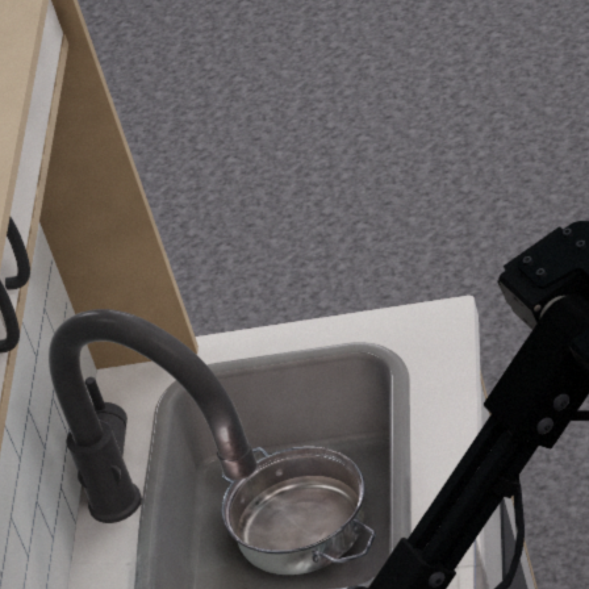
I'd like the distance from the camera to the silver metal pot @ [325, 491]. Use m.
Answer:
1.86 meters.
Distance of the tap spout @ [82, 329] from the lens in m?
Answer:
1.67 meters.
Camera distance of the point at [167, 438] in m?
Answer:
1.85 meters.
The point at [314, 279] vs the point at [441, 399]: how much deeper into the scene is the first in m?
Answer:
1.13 meters.
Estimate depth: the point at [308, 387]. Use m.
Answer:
1.88 meters.
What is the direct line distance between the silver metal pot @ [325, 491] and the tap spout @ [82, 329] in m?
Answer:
0.27 meters.
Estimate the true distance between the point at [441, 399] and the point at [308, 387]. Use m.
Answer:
0.11 meters.
